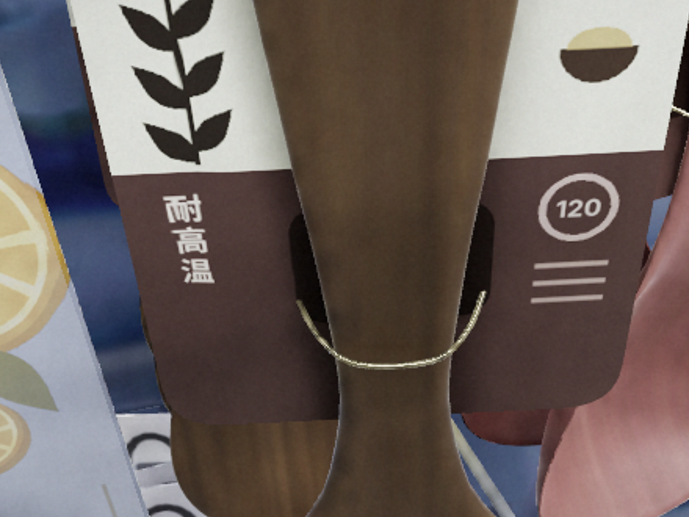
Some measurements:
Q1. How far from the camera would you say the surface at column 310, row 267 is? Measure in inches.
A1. 4.5 in.

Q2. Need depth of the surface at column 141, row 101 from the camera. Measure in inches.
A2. 4.0 in.

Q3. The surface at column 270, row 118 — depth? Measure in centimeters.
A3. 10.2 cm.

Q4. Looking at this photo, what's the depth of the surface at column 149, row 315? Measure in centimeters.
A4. 11.9 cm.

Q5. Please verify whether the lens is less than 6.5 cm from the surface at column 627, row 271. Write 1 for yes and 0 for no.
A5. 0

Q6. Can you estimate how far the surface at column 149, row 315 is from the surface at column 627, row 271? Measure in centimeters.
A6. 6.8 cm.

